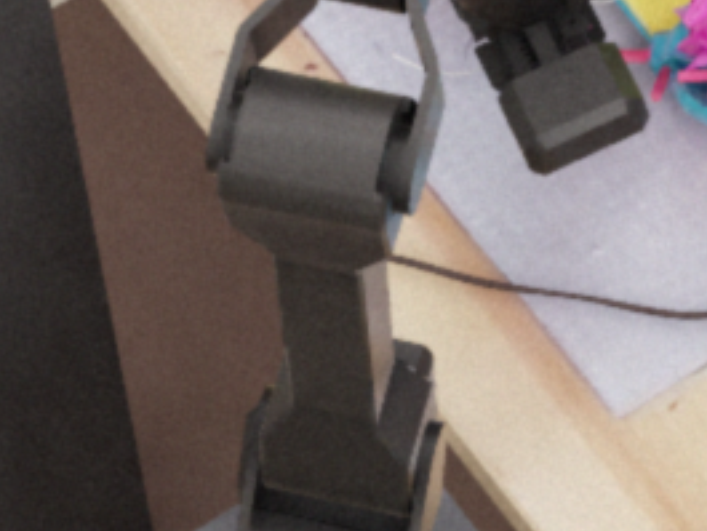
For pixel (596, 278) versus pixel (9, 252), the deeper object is pixel (9, 252).
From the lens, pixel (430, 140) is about 155 centimetres away.
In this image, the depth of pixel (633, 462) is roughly 191 centimetres.
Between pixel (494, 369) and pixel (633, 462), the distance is 8 centimetres.
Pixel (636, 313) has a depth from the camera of 195 centimetres.
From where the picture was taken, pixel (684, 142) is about 199 centimetres away.
